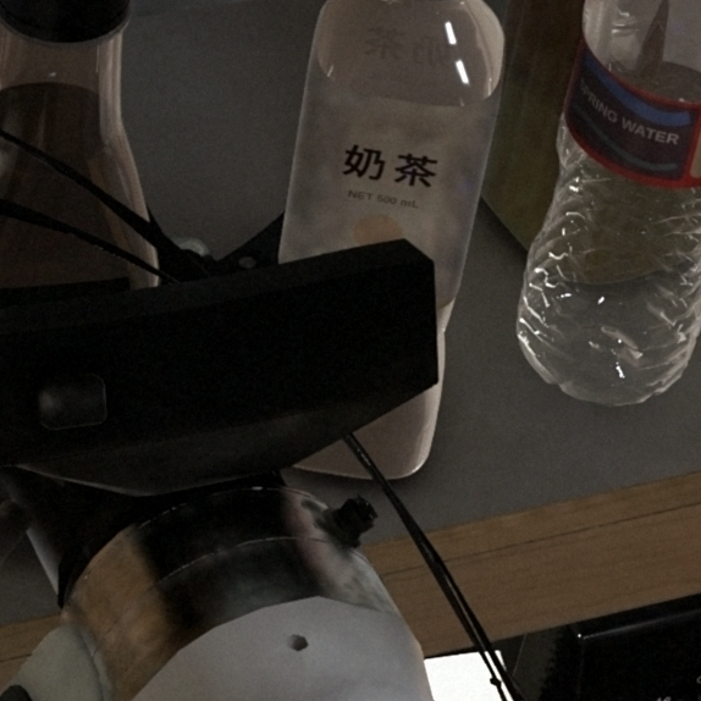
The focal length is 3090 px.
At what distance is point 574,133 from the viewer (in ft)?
3.29

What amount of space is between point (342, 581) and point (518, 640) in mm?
812

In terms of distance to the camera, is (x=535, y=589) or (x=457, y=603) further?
(x=535, y=589)

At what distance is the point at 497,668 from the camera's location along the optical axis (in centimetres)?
92.5

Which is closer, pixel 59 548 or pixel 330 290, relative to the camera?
pixel 330 290

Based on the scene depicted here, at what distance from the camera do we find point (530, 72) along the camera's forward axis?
108.1 centimetres

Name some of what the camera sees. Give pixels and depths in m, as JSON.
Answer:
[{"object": "clear bottle", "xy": [628, 210], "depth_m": 1.001}]

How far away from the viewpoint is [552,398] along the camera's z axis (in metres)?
1.07

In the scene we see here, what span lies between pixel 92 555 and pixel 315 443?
0.07 meters

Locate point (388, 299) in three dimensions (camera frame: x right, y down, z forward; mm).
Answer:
(10, -13, 795)

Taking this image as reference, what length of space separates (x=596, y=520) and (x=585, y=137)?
0.14 meters

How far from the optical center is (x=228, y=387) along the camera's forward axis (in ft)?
2.58

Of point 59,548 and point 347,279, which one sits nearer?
point 347,279

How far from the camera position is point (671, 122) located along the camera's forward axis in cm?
97.3

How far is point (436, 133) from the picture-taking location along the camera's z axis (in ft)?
3.03

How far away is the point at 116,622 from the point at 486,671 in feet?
1.67

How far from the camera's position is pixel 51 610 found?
974 millimetres

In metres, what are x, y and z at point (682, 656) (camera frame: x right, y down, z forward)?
(0.154, 0.142, 1.441)
